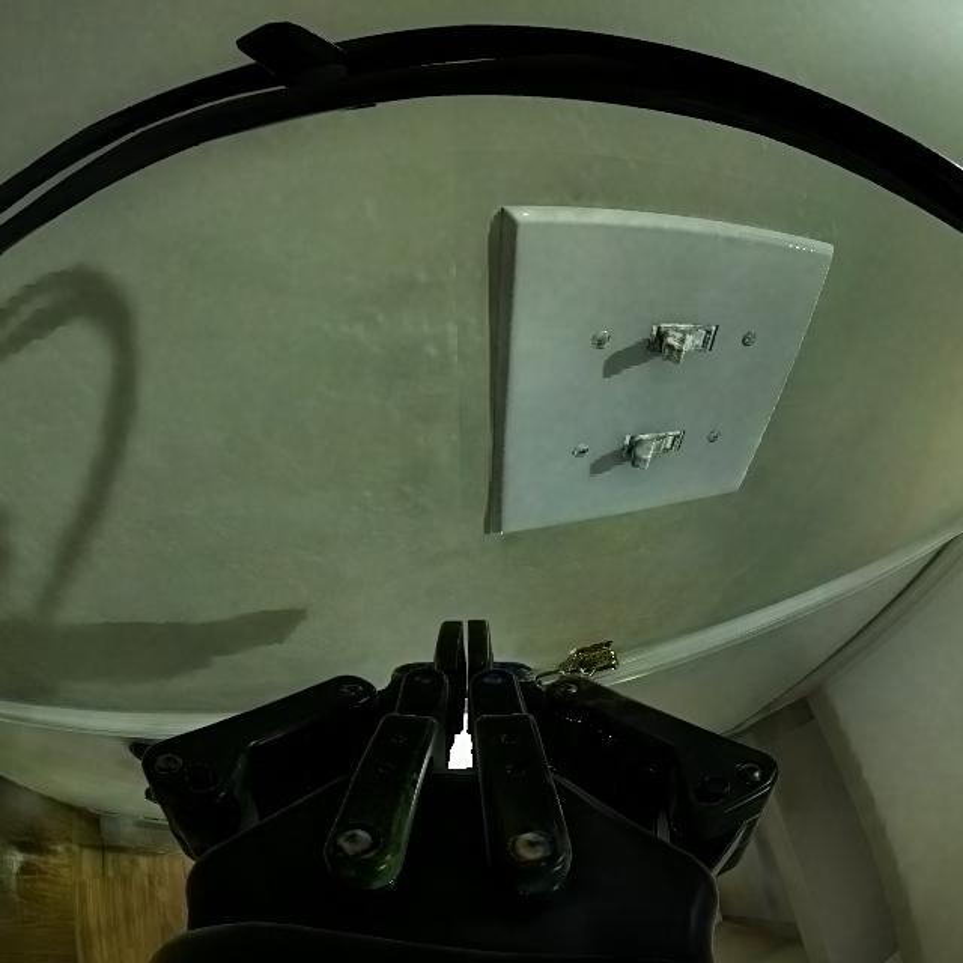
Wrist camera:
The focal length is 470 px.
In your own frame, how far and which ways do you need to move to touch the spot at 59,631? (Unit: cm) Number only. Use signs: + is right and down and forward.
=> (-24.6, 3.6, 2.9)
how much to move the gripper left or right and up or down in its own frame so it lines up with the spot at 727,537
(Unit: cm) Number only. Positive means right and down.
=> (14.9, -1.2)
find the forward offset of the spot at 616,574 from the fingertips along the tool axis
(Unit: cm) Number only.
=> 9.0
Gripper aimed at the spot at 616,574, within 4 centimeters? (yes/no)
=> no
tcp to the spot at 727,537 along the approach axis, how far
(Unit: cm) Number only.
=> 9.5
